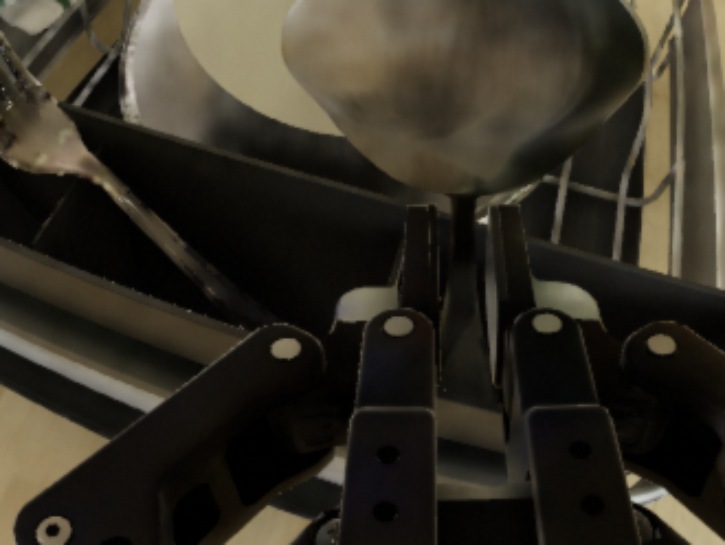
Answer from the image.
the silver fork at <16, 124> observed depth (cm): 18
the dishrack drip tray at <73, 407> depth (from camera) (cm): 25
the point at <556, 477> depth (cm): 8
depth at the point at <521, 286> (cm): 13
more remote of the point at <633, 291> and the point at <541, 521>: point at <633, 291>
